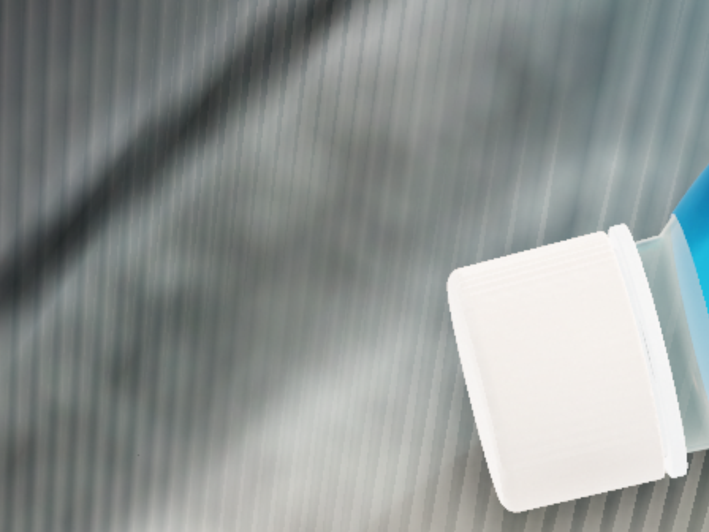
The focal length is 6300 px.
From this vantage point, how far off is point (618, 330)? Answer in a sentence.
Answer:
I'd say 73.2 centimeters.
depth from camera for point (701, 258)
Answer in a sentence.
Answer:
The depth is 73.4 centimeters.
From point (594, 472), how far is point (611, 287)? Answer in a sentence.
Answer:
My estimate is 2.2 centimeters.
